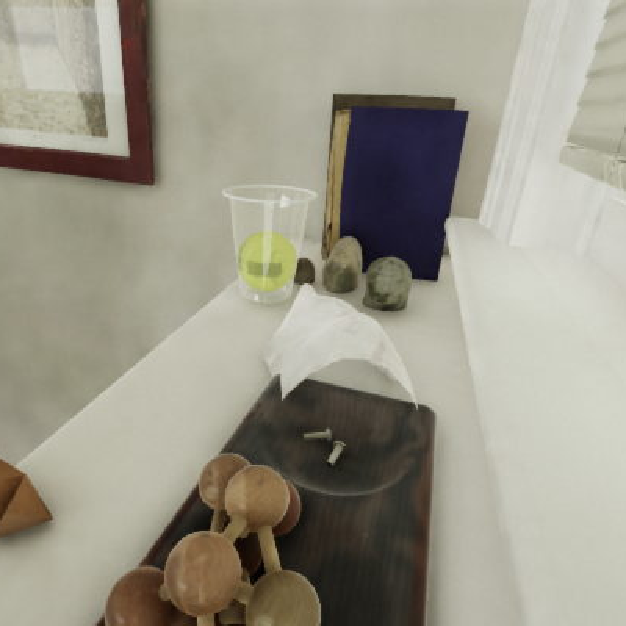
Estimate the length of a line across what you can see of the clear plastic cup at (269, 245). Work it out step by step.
Actual size ~ 13.3 cm
Edge pixels: (269, 184), (269, 303)
Size in the image = 303 - 184 = 119 px
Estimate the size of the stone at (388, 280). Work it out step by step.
Actual size ~ 5.7 cm
Edge pixels: (384, 311), (392, 256)
Size in the image = sqrt((392 - 384)**2 + (311 - 256)**2) = 56 px
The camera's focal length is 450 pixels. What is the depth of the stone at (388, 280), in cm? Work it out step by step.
Distance from the camera = focal length * actual size / size in the image = 450 * 5.7 / 56 = 45.8 cm
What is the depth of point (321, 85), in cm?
63.4
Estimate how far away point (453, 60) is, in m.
0.579
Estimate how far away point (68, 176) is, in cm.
80.2
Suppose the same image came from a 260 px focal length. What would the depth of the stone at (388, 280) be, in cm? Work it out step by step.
Distance from the camera = focal length * actual size / size in the image = 260 * 5.7 / 56 = 26.5 cm
